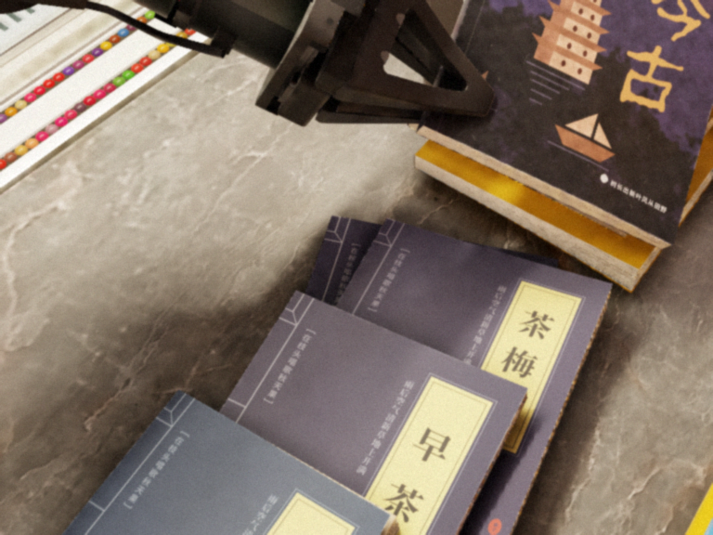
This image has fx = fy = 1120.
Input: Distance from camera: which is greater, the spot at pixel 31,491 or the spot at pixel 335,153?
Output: That would be the spot at pixel 335,153.
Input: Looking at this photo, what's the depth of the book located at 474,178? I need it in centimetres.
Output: Looks like 63.1 centimeters.
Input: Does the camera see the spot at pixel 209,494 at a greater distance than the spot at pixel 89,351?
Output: Nope
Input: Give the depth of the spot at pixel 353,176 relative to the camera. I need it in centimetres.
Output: Looks like 66.2 centimeters.
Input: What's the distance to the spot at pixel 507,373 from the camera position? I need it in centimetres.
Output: About 55.7 centimeters from the camera.
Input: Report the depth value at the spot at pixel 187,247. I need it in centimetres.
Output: Around 63.1 centimeters.
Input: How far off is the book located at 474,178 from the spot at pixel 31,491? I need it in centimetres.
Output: Looks like 28.9 centimeters.
